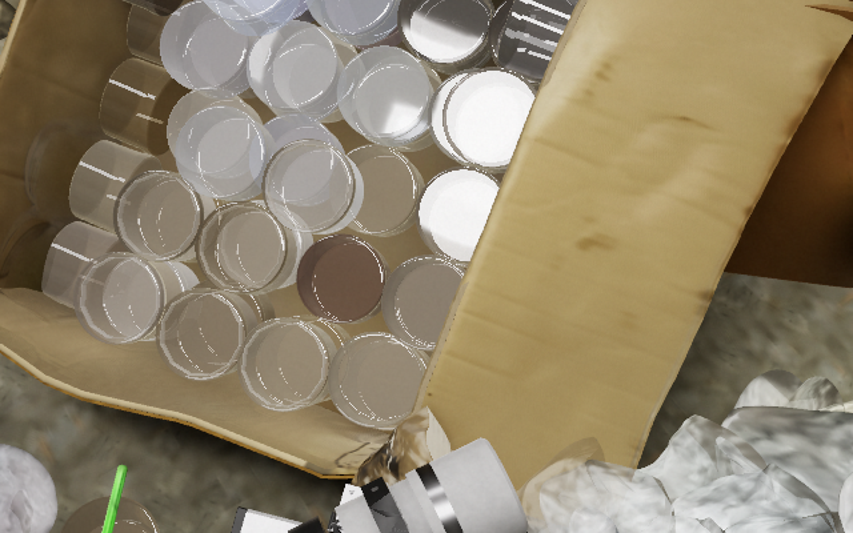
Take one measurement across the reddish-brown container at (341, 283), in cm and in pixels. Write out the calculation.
True size ≈ 9.3 cm
Opposite edges: (330, 322), (353, 235)
Size in pixels = √((353 − 330)² + (322 − 235)²) = 90 px
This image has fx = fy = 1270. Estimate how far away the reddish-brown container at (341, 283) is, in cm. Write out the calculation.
Distance from the camera = focal length × true size / size in pixels = 1270 × 9.3 / 90 = 131.2 cm
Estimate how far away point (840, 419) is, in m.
1.211
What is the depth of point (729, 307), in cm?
147.3
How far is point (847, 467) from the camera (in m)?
1.207
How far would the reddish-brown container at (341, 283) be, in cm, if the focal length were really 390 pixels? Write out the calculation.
Distance from the camera = focal length × true size / size in pixels = 390 × 9.3 / 90 = 40.3 cm
